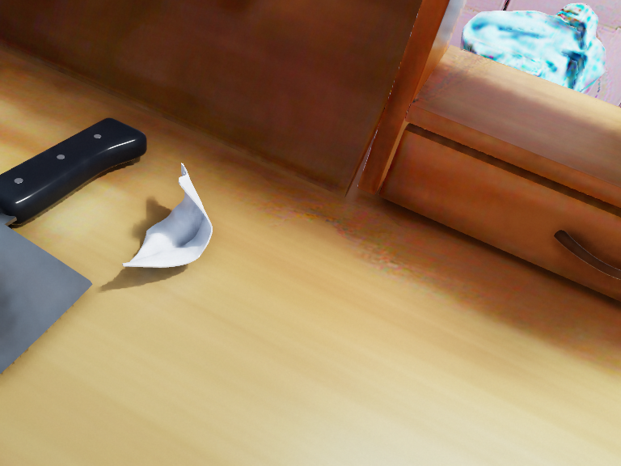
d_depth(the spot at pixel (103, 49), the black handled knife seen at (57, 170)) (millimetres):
101
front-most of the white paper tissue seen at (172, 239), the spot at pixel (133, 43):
white paper tissue seen at (172, 239)
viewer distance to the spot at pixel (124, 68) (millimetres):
370
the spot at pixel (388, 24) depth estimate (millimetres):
336
